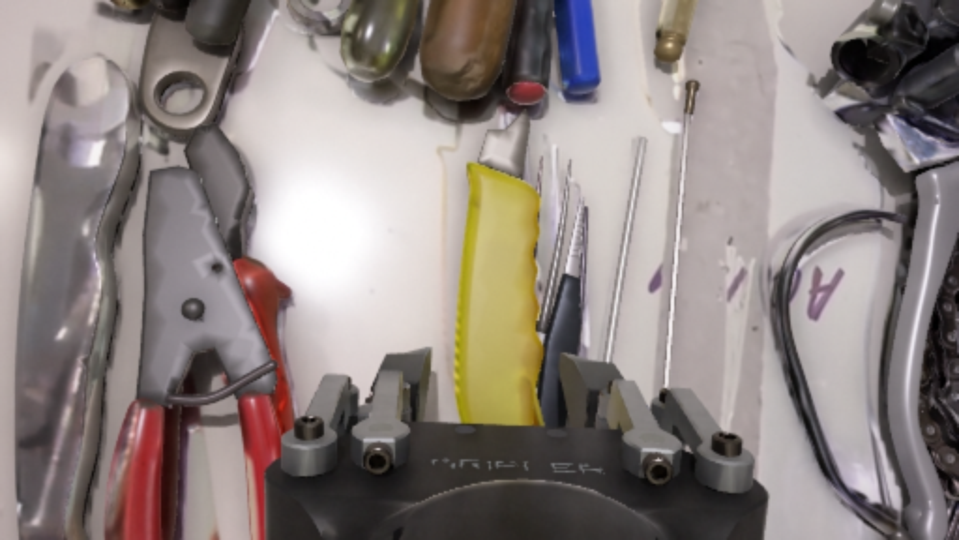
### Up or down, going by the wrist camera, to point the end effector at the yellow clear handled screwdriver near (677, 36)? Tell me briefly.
Camera frame says up.

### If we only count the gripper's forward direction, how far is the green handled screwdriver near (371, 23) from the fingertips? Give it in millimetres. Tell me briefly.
Roughly 34 mm ahead of the tips.

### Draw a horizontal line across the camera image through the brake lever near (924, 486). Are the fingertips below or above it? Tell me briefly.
The fingertips appear above the brake lever near (924, 486) in the camera image.

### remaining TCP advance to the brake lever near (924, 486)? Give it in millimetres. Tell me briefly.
9 mm or so.

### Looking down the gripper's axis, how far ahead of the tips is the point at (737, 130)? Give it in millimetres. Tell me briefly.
Roughly 72 mm.

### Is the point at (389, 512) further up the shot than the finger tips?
No.

